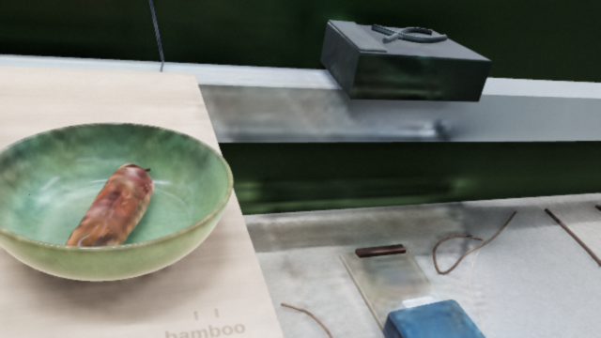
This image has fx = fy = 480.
Seen from the camera, point x=250, y=265 lies at a depth of 424 mm.
Seen from the camera, point x=405, y=174 lies at a depth of 1364 mm.
Seen from the camera, point x=538, y=123 lies at a depth of 1197 mm.
Seen from the camera, point x=111, y=139 lies at a depth of 484 mm.
Seen from the camera, point x=221, y=315 lies at a depth of 369 mm.
Seen from the camera, point x=554, y=124 lies at a depth of 1216 mm.
Along the camera's viewing axis, point x=590, y=89 is 1261 mm out.
